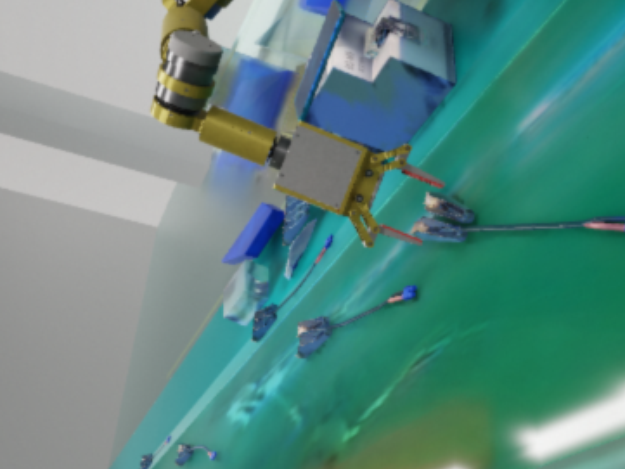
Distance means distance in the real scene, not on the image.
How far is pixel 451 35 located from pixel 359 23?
0.460 ft

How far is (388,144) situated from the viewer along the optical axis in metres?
1.118

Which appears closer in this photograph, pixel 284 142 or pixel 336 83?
pixel 284 142

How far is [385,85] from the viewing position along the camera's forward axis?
1.012 m

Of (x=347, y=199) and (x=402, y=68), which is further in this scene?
(x=402, y=68)

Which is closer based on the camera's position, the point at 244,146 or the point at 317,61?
the point at 244,146

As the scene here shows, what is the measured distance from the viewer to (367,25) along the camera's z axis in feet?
3.518

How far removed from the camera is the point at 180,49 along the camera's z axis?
817 mm

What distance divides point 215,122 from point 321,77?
0.776 feet

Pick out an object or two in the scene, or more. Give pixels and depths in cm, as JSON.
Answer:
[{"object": "blue block", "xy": [265, 229], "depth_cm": 174.1}]

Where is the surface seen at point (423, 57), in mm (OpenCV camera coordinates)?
(158, -252, 996)

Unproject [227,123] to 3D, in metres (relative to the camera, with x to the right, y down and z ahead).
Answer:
(-0.104, -0.136, 0.866)

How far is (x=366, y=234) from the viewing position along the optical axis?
89.2cm

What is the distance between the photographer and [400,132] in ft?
3.583

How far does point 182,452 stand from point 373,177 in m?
1.424

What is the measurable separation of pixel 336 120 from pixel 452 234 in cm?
29.5

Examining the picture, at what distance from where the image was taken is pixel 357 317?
1118 mm

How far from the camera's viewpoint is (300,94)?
43.27 inches
